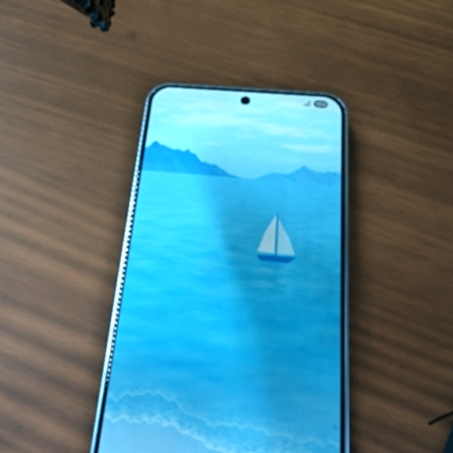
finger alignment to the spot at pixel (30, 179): left: 51 millimeters and up: 11 millimeters
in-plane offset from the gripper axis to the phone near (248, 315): right: 23 millimeters and down: 17 millimeters
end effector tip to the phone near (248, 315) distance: 70 millimeters
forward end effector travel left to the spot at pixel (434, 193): 102 millimeters
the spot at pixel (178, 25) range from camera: 214 millimeters
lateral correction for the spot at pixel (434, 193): right
